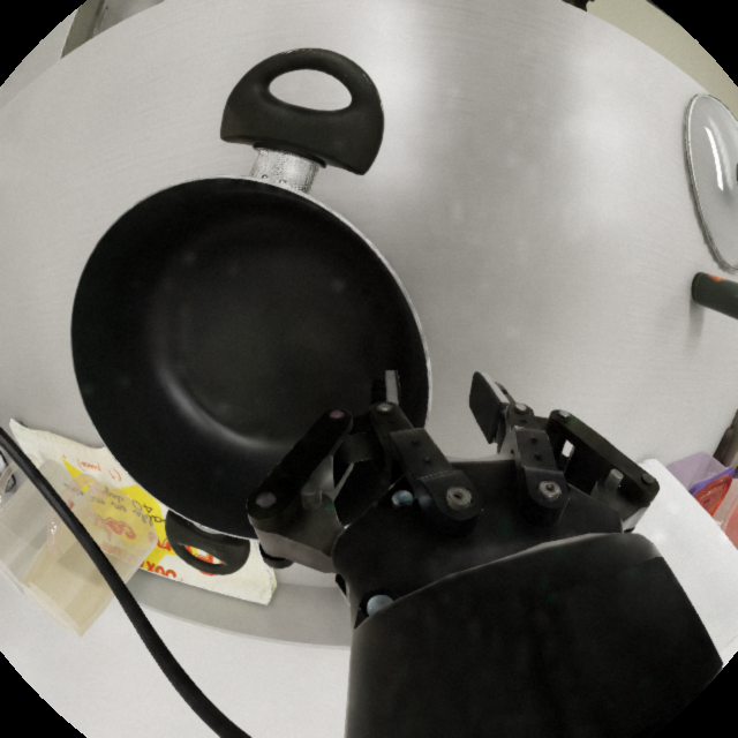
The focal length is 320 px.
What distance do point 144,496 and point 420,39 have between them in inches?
22.97

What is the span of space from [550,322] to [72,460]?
63.7 cm

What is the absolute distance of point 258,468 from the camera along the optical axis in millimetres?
280

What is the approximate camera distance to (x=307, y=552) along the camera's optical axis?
0.236ft

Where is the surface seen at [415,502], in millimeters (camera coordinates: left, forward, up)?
(-12, 79, -35)

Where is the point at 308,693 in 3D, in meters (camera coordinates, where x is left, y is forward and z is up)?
(0.077, 0.250, -0.411)

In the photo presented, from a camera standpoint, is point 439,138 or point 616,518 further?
point 439,138

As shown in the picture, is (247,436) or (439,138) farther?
(247,436)

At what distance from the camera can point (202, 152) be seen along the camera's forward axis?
7.69 inches

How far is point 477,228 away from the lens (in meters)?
0.22

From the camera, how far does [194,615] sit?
1.049 feet

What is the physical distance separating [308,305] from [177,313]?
4.84 inches

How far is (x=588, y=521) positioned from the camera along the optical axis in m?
0.07

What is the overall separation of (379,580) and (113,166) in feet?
1.20

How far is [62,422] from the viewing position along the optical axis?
30.0cm

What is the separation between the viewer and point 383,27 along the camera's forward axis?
0.503ft

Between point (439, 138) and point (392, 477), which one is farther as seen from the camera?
point (439, 138)
